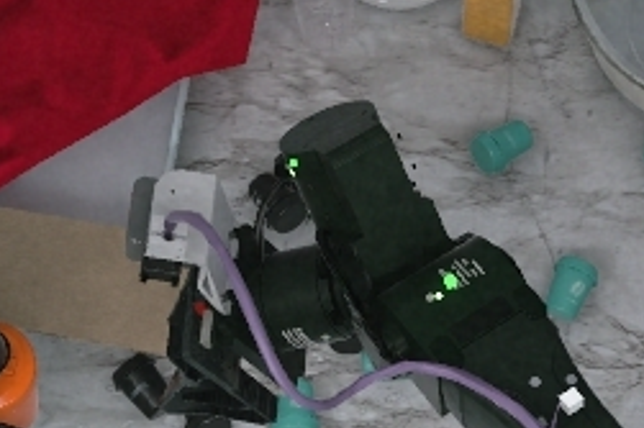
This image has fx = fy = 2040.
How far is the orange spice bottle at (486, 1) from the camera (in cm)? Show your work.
True span: about 4.4 cm
Endpoints: (464, 0), (520, 4)
Apparent span = sqrt((520 - 464)^2 + (4 - 0)^2) = 56 px
Depth = focal length * true span / apparent span = 2040 * 4.4 / 56 = 160.3 cm
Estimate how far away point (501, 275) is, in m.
1.059
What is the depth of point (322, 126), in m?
1.108
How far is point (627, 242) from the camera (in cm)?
156.7
